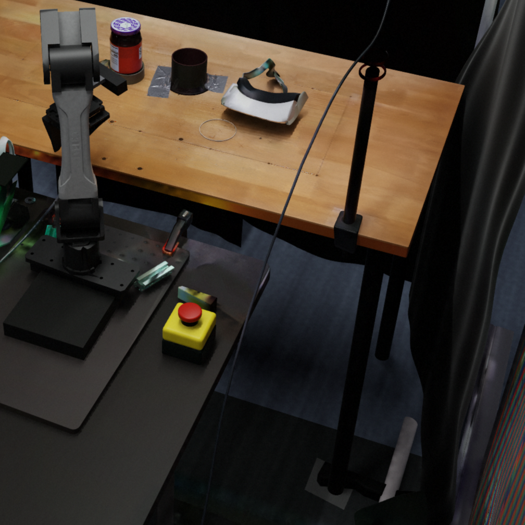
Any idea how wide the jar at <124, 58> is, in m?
approximately 0.07 m
